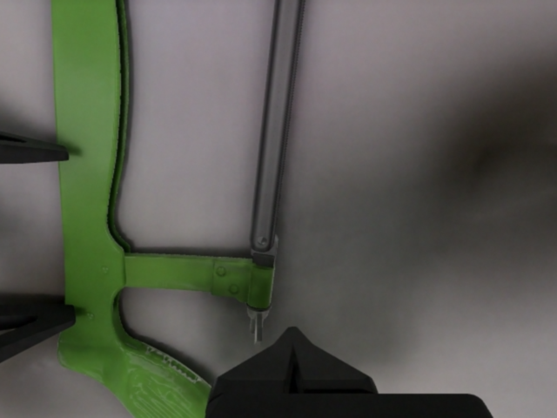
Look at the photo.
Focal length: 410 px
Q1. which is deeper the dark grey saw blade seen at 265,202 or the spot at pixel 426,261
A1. The spot at pixel 426,261 is the more distant one.

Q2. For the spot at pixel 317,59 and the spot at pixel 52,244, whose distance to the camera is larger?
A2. The spot at pixel 52,244 is further away.

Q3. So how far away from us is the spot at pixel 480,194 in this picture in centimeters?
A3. Roughly 19.0 cm.

